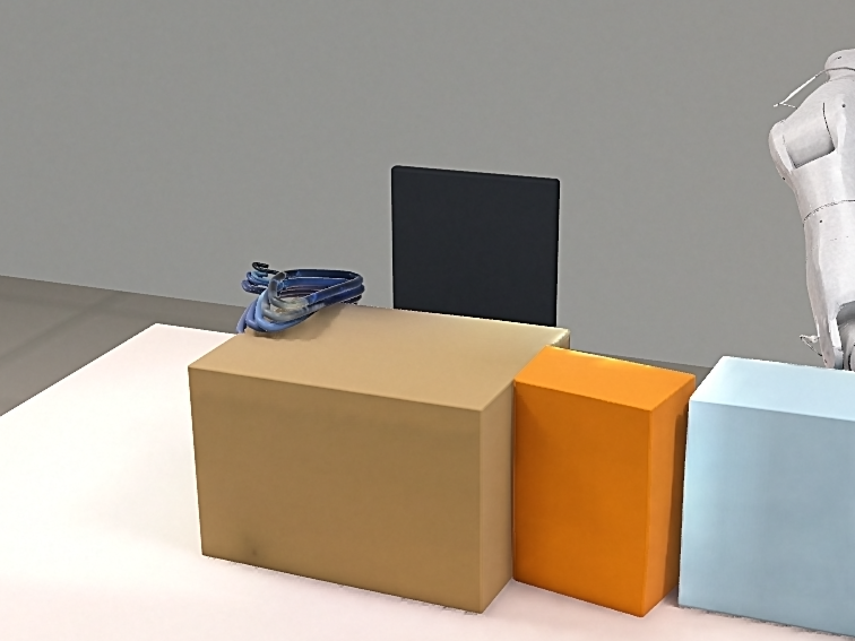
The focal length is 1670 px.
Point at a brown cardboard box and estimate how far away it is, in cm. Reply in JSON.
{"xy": [299, 438], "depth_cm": 207.7}
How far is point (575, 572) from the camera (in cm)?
206.2
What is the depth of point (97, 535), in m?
2.299
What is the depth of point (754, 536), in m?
1.967
